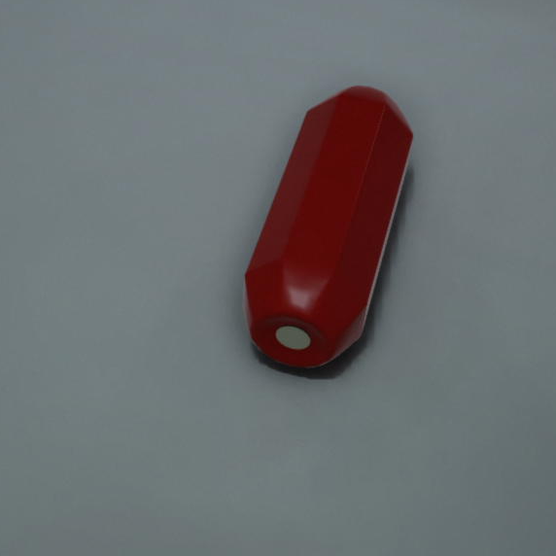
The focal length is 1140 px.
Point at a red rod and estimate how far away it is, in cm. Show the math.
Position in the image: (321, 255)
Edges: (269, 209), (386, 241)
Apparent size = √((386 − 269)² + (241 − 209)²) = 121 px
Actual size ≈ 1.9 cm
Distance = focal length × actual size ÷ apparent size = 1140 × 1.9 ÷ 121 = 17.9 cm
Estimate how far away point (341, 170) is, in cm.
17.7
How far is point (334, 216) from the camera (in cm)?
17.1
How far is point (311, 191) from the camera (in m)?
0.17
